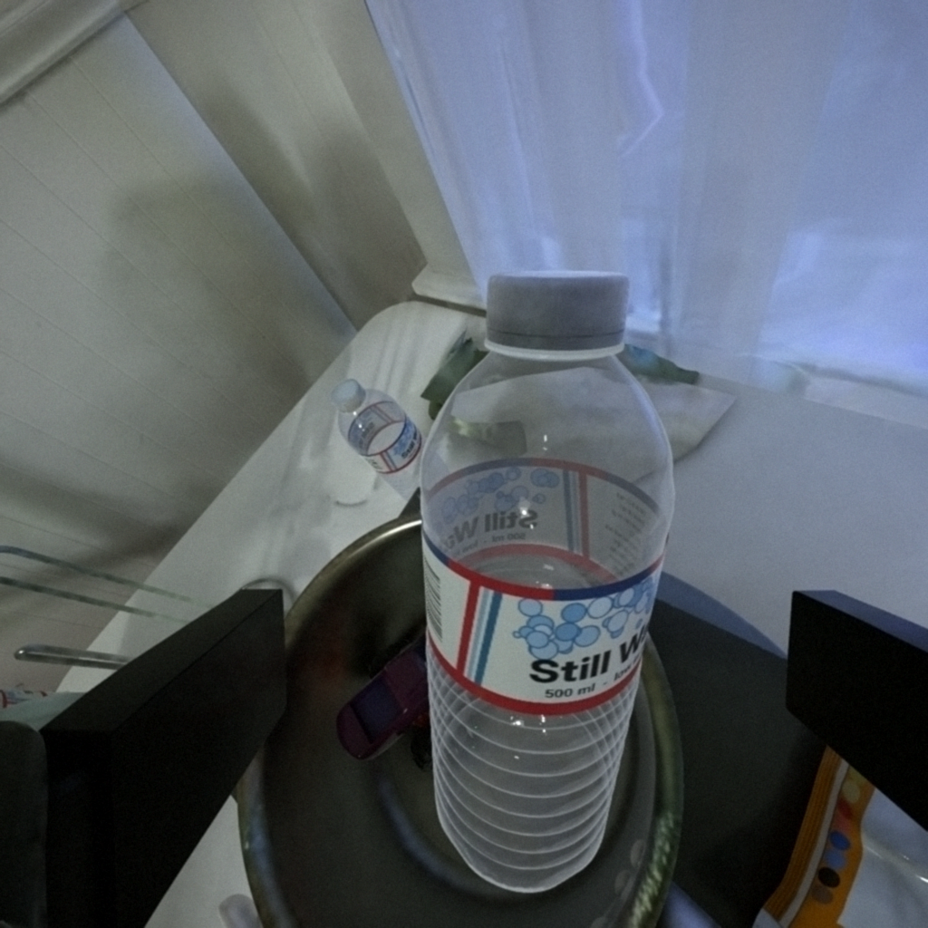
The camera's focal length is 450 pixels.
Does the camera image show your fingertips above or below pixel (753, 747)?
above
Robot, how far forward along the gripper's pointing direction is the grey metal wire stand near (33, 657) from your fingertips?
approx. 0.217 meters
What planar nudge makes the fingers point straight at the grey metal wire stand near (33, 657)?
left: 0.315 meters and down: 0.123 meters
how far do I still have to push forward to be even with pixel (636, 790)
approx. 0.078 meters
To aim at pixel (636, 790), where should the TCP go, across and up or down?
right: 0.055 meters and down: 0.104 meters
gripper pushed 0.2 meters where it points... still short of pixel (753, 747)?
nope
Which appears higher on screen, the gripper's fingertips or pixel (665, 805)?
the gripper's fingertips
